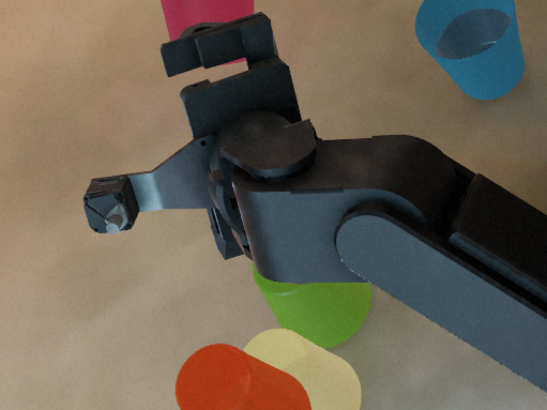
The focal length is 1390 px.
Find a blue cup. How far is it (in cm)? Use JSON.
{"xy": [480, 14], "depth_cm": 111.8}
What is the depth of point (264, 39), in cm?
82.1
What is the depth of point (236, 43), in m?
0.824
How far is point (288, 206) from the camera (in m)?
0.725
